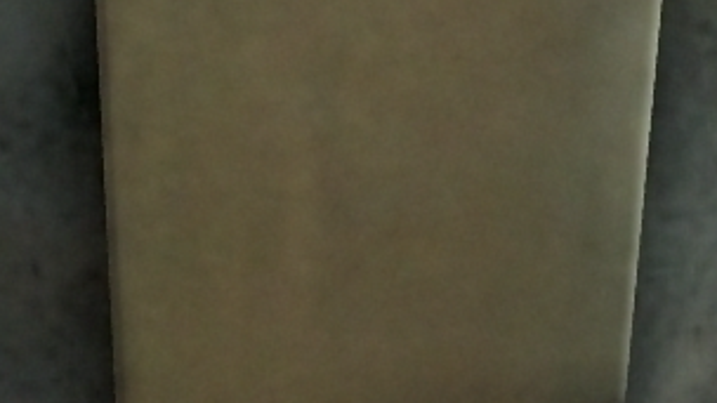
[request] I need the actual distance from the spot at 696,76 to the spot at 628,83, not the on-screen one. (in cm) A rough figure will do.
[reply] Roughly 2 centimeters.
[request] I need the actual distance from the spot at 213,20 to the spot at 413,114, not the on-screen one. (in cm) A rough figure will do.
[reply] Roughly 1 centimeter.
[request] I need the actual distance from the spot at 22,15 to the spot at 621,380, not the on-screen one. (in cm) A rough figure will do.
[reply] Roughly 4 centimeters.
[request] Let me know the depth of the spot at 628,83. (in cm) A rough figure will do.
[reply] Close to 7 centimeters.
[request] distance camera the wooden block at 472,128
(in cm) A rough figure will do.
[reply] It's about 7 centimeters away.
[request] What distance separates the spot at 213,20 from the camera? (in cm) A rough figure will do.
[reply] About 7 centimeters.
